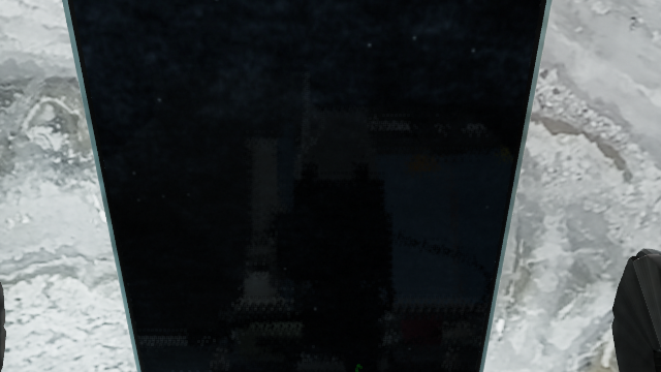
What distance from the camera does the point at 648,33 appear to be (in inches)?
9.37

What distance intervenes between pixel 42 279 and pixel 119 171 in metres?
0.114

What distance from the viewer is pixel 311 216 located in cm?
12.7

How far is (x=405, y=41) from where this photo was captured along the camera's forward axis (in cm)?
10.9

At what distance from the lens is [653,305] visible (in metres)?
0.098

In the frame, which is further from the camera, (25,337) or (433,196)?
(25,337)

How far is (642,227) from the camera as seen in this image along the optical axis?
0.223 m

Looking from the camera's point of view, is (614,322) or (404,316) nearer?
(614,322)

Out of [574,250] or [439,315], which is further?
[574,250]

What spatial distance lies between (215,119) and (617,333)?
7.0 centimetres

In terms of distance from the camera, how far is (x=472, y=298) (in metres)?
0.138

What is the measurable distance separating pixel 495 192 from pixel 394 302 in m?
0.030

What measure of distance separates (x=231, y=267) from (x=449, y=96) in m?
0.050

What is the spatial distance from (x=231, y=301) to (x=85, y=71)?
0.051 meters

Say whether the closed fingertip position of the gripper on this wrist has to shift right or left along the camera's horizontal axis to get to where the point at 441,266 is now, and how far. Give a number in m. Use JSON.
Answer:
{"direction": "right", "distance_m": 0.023}

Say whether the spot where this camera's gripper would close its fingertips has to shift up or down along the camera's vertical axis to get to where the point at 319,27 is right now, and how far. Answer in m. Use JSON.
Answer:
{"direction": "up", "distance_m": 0.039}

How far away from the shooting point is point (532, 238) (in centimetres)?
22.2

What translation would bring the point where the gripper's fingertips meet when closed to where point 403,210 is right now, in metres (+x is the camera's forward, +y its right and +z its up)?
(0.017, 0.016, 0.011)

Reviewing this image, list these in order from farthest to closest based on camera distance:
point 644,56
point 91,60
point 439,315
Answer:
point 644,56 > point 439,315 > point 91,60

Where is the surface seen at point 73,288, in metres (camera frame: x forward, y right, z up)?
(0.218, -0.077, -0.031)

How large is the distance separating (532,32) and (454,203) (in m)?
0.032

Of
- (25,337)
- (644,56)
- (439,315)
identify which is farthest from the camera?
(644,56)

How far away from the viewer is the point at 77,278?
21.9cm

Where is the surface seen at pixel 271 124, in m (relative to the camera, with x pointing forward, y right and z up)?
(0.117, -0.009, 0.010)

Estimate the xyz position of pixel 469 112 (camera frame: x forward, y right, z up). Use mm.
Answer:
(116, 22, 12)

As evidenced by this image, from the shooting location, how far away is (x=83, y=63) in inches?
4.35

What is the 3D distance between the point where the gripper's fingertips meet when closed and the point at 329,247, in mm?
23
